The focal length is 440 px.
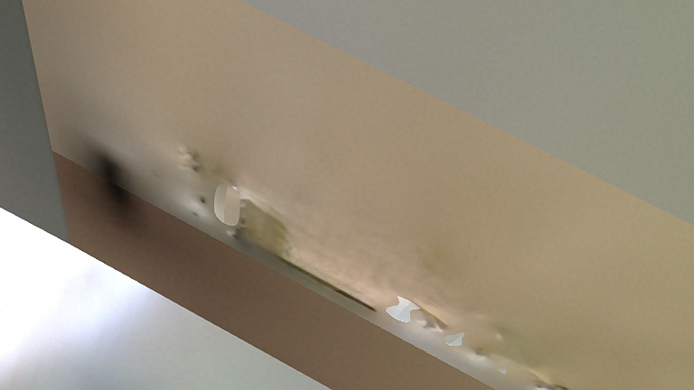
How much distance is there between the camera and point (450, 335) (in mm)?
1228

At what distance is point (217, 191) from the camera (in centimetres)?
120.9

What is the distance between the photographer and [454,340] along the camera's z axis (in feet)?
4.043

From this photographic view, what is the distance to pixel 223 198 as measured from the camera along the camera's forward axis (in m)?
1.205

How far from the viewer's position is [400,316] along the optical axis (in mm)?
1250

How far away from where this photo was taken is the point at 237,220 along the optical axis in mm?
1268

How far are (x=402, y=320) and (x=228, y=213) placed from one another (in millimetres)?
582

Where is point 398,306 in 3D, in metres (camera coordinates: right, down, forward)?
(0.143, 0.313, 1.234)

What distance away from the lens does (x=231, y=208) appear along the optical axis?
1.223m

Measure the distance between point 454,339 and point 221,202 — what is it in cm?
75.2

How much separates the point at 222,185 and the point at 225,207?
0.074 m

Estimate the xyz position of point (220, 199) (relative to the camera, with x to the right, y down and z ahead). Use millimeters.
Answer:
(-352, 14, 1219)

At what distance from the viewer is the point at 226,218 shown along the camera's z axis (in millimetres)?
1265

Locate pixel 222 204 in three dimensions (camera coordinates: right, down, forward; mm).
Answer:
(-346, 26, 1224)

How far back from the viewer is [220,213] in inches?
49.63
